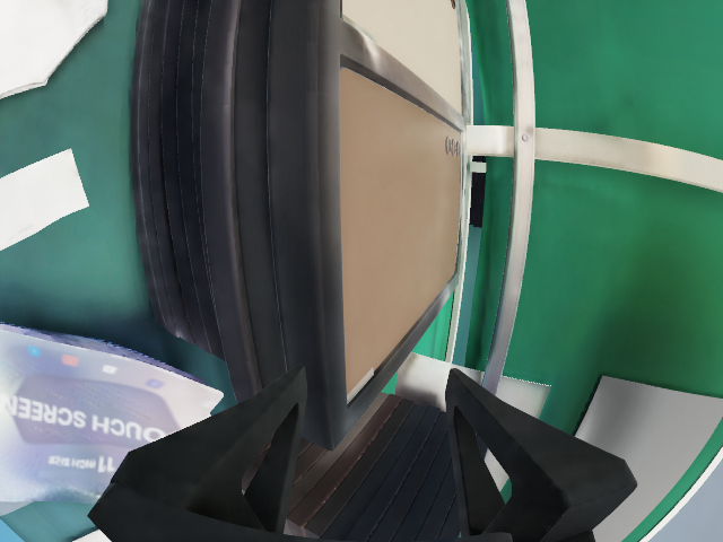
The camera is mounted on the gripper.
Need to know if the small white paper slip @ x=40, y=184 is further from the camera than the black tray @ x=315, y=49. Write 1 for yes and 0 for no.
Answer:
1
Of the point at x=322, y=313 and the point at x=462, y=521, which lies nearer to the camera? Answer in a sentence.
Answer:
Between the point at x=322, y=313 and the point at x=462, y=521, the one that comes first in depth is the point at x=462, y=521.
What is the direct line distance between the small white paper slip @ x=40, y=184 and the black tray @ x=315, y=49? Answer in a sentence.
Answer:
The estimated distance from the black tray @ x=315, y=49 to the small white paper slip @ x=40, y=184 is 248 millimetres.
